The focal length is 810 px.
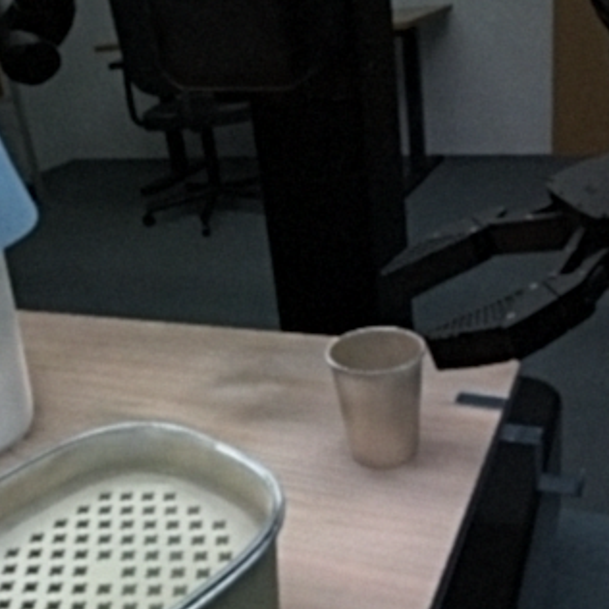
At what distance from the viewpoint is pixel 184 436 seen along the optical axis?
1.327 feet

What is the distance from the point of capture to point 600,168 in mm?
510

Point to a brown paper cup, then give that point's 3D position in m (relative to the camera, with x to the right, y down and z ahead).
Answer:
[384, 415], at (0.054, 0.075, 0.550)

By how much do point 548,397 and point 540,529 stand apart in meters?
0.258

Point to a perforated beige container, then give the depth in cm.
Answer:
(81,469), 41.6 cm

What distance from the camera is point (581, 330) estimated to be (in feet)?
7.165

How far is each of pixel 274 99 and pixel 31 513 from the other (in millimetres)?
663

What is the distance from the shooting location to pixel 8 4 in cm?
105.6

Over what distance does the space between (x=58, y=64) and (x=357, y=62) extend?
16.23 inches

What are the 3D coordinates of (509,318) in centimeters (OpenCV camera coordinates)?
(11.3, 0.8, 44.3)

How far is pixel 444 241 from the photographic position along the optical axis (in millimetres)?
546

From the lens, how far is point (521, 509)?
105.5cm

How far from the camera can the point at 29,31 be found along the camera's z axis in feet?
3.379

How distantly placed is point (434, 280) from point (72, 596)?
310mm

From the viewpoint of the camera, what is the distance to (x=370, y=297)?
1.077 m

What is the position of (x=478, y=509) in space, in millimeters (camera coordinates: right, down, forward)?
(230, 270, 1065)
